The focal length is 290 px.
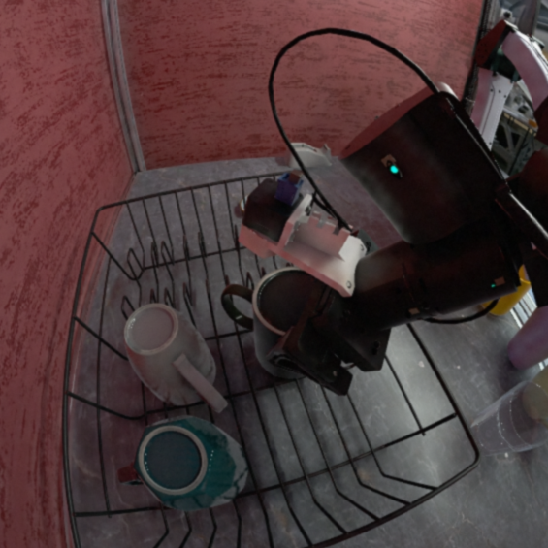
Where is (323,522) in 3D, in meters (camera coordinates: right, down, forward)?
(0.049, 0.259, 0.217)

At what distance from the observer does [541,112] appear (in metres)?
0.222

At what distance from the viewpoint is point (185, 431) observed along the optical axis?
6.45 inches

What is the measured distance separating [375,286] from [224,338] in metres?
0.244

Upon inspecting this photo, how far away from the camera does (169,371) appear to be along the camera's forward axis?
0.223 metres

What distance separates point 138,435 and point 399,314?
12.14 inches

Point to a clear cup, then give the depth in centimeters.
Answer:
[531,423], 21.2 centimeters

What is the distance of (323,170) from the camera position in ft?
2.219

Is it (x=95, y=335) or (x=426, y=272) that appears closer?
(x=426, y=272)

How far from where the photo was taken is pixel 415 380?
32.6 cm

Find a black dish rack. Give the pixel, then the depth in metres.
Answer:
(99, 513), 0.148 metres

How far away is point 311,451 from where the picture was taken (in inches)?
10.72

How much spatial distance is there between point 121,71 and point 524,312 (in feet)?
3.297

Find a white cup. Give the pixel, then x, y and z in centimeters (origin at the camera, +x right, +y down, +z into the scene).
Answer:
[186,362], at (-7.4, 7.4, 22.6)

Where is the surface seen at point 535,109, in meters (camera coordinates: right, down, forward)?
(0.363, -0.235, 0.232)

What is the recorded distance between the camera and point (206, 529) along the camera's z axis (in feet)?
0.685

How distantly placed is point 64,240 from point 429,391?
57.0 cm

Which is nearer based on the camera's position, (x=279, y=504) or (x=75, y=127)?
(x=279, y=504)

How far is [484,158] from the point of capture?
0.092 m

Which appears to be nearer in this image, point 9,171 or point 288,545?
point 288,545
